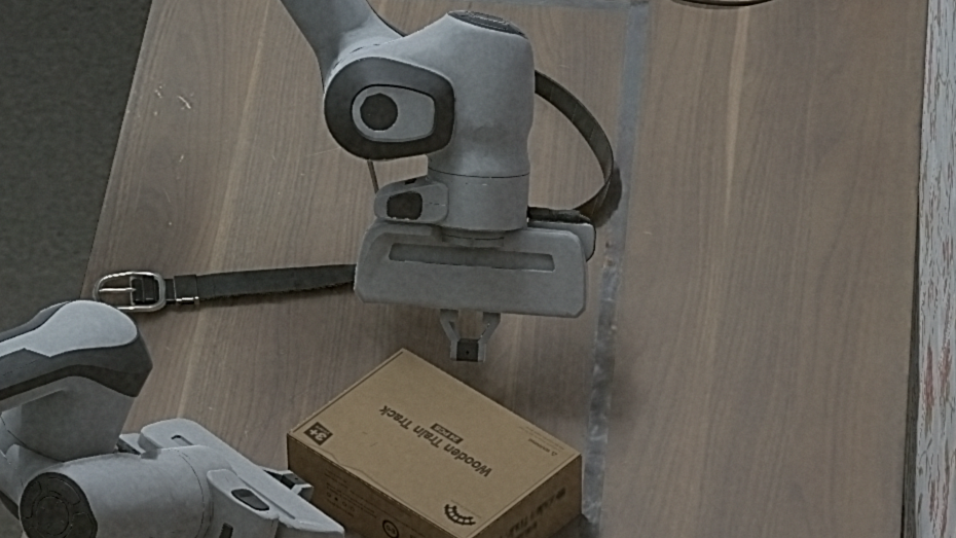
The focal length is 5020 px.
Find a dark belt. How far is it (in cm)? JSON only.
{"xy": [205, 288], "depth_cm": 446.2}
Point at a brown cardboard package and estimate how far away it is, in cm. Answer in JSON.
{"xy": [512, 494], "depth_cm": 418.6}
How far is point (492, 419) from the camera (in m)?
4.253
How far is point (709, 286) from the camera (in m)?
4.482
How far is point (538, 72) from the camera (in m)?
4.667
